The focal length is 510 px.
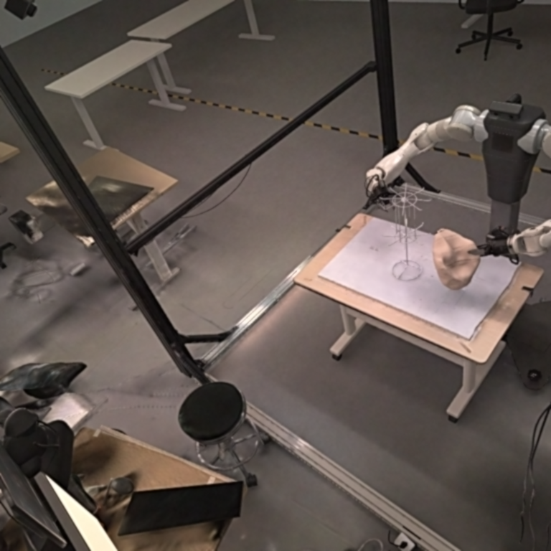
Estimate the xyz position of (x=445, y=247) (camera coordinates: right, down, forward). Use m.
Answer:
(0.703, -0.117, 2.134)

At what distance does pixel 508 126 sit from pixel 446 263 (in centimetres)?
59.0

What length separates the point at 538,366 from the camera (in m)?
2.581

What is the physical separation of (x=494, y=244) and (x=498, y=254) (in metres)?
0.044

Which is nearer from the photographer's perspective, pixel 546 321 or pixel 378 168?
pixel 378 168

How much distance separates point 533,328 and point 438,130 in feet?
3.949

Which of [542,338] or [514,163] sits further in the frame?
[542,338]

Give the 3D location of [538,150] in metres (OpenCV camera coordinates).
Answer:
(1.059, -0.504, 2.073)

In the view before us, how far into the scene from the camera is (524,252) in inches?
78.17

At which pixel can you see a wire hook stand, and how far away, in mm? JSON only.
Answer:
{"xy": [406, 200], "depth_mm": 2179}

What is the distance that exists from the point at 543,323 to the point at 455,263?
3.127 feet

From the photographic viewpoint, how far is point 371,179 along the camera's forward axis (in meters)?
2.436

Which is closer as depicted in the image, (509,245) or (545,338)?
(509,245)

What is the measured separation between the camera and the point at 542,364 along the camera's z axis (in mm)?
2581

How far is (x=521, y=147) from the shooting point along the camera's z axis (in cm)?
205.9

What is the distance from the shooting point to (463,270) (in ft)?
7.066

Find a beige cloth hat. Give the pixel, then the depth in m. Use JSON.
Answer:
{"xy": [453, 245], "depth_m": 2.161}

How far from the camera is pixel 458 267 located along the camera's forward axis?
2161 millimetres

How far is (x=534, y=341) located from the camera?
2685mm
